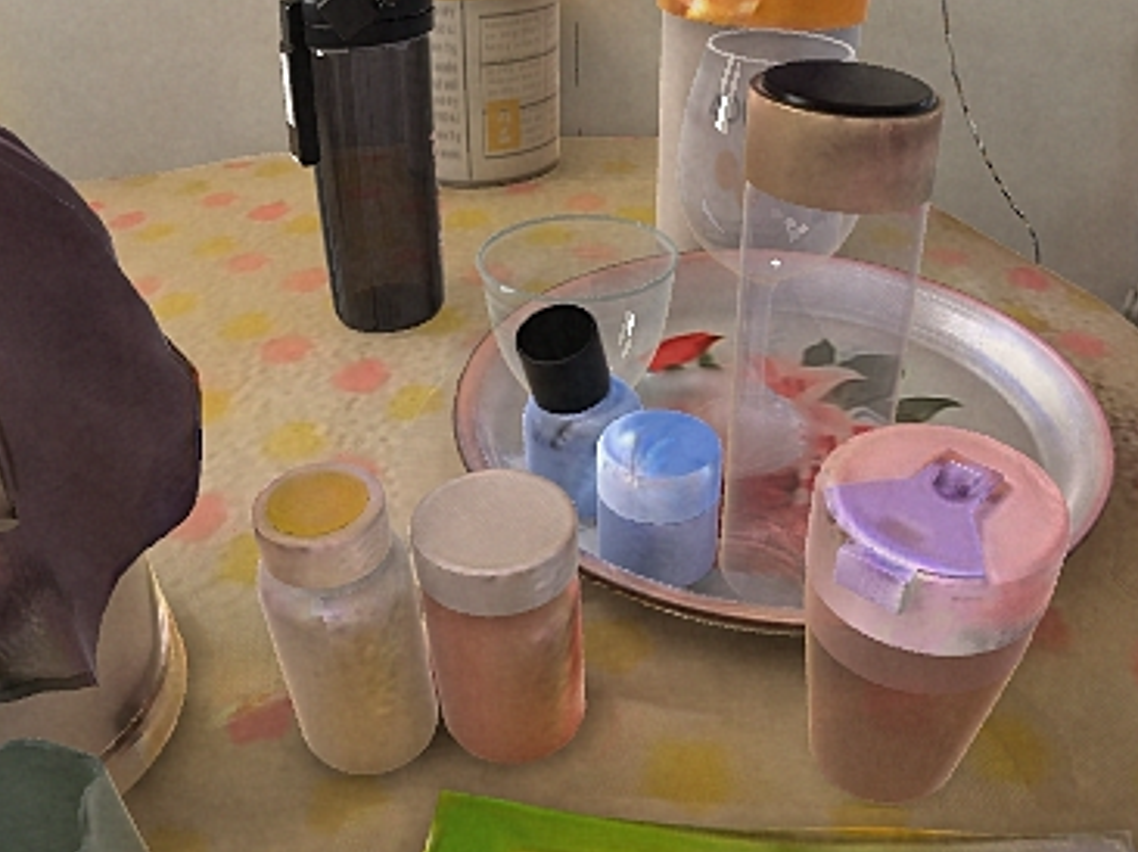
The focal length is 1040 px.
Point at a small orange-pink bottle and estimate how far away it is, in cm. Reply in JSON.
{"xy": [517, 694], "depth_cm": 32.6}
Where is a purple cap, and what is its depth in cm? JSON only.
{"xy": [76, 393], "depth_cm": 26.3}
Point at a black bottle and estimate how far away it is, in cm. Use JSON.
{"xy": [387, 166], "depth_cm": 53.3}
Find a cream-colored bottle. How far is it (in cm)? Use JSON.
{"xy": [352, 698], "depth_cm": 31.4}
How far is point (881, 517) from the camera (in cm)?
28.2
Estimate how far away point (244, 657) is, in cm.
37.9
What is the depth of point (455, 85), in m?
0.736
